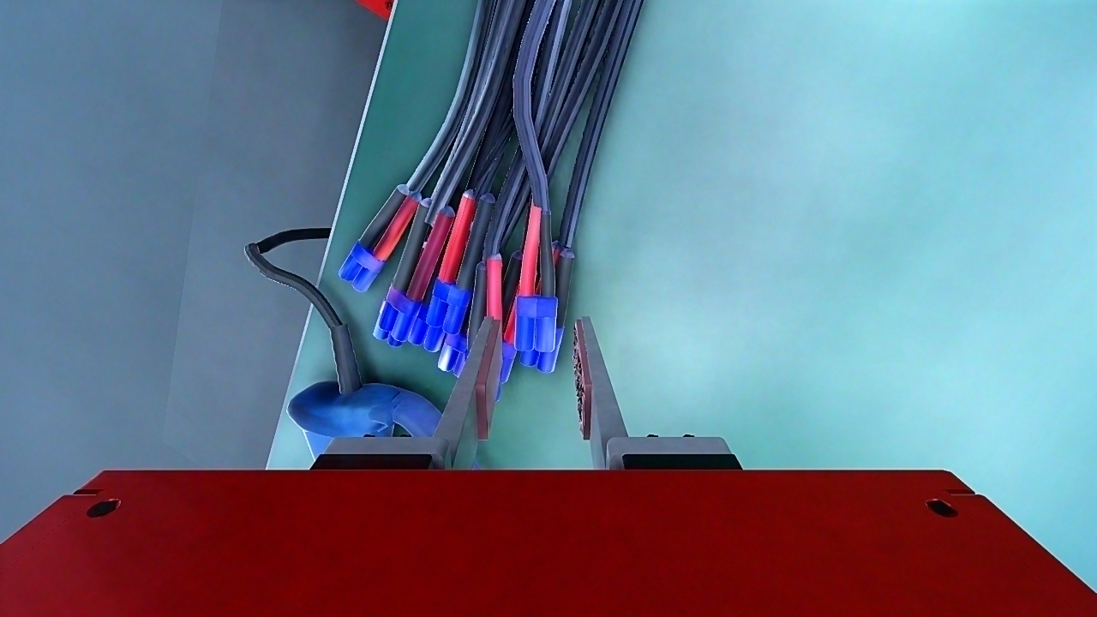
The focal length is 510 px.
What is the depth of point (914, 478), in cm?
9.5
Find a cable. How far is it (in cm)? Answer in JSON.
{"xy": [456, 110], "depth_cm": 22.2}
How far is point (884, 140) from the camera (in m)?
0.18
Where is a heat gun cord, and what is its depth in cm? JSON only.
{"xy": [253, 250], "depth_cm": 27.4}
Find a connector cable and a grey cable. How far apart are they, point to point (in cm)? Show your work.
Connector cable: pixel (545, 306), depth ≈ 22.4 cm
Grey cable: pixel (529, 141), depth ≈ 20.8 cm
Gap in the image plane ≈ 6.7 cm
Depth gap = 22.4 − 20.8 = 1.6 cm
Total distance = √(gap in the image plane² + depth gap²) = √(6.7² + 1.6²) = 6.9 cm
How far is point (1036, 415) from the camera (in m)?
0.20
